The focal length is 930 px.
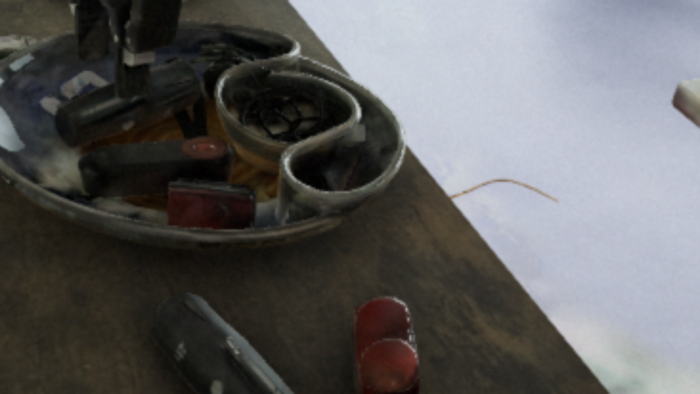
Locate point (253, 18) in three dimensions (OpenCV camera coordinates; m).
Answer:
(-0.092, -0.170, 0.884)

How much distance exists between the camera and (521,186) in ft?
6.884

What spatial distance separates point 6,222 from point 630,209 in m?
1.709

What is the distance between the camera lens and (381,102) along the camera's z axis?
2.265ft

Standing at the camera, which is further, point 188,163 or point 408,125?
point 408,125

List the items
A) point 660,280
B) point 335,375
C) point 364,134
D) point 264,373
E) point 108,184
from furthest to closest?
point 660,280, point 364,134, point 108,184, point 335,375, point 264,373

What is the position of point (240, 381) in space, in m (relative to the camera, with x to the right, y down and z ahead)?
(-0.054, 0.091, 0.462)

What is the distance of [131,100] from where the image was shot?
0.647 meters

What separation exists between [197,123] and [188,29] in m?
0.108

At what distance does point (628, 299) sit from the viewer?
5.919 feet

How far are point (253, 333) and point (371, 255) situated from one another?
107 millimetres

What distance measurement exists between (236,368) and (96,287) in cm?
12.7

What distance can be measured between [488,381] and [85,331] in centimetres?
22.5

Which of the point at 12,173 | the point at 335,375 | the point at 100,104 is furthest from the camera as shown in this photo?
the point at 100,104

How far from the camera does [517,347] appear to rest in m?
0.548

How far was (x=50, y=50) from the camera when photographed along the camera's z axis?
69.6cm

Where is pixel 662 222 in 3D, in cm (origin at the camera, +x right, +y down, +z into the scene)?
(69.9, 5.8, 204.4)

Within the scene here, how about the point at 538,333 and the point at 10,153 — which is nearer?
the point at 538,333

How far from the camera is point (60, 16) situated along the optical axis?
0.836m

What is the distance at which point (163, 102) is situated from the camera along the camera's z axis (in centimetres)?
66.0

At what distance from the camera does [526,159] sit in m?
2.200

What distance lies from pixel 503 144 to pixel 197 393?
6.039 feet

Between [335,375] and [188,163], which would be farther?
[188,163]
